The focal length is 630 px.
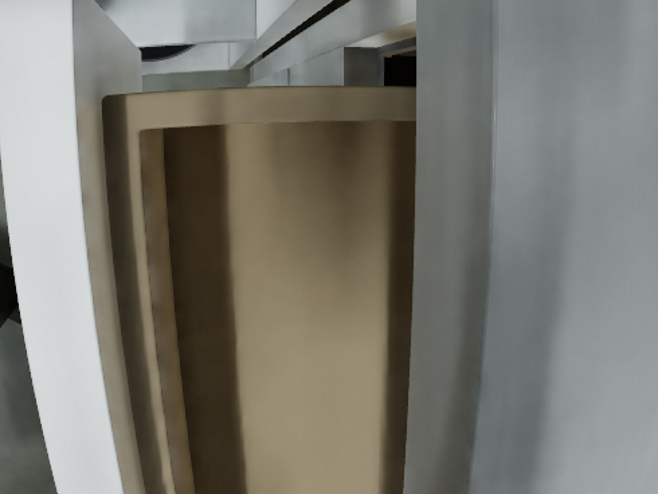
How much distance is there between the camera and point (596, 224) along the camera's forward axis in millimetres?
112

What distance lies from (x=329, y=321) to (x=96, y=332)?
0.640ft

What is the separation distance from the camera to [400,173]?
31.5cm

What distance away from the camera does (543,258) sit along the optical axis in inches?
4.36

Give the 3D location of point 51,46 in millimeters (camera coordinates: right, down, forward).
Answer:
(-59, -44, 123)

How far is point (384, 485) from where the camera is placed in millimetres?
355

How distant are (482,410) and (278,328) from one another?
0.694 ft

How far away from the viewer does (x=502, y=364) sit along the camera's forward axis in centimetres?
11.4

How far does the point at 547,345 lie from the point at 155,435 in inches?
4.79

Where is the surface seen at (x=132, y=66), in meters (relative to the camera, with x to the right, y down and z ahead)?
(-0.083, -0.078, 0.254)

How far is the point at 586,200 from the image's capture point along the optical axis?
0.110m

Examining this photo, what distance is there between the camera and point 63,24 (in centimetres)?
12.2

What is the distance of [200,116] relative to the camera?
16.5 centimetres

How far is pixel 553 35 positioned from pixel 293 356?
24.8 centimetres

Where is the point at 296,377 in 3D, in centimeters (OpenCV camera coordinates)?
(-1.7, 6.9, 32.7)

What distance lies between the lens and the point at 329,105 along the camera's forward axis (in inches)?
6.74
